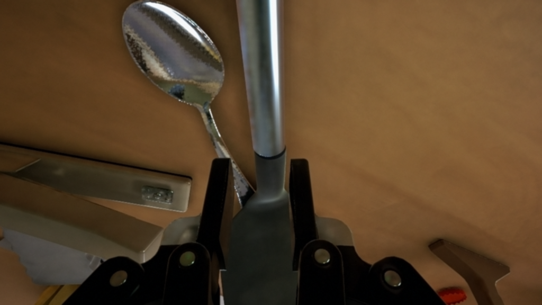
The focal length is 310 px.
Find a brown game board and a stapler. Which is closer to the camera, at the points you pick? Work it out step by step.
Brown game board: at (482, 286), depth ≈ 26.7 cm
Stapler: at (62, 215), depth ≈ 18.1 cm
Compare the depths: 18.1 < 26.7
Closer: stapler
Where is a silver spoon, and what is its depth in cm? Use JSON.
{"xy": [175, 49], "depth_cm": 15.3}
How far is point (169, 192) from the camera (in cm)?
22.4
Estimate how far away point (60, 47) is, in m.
0.159
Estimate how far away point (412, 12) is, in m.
0.146
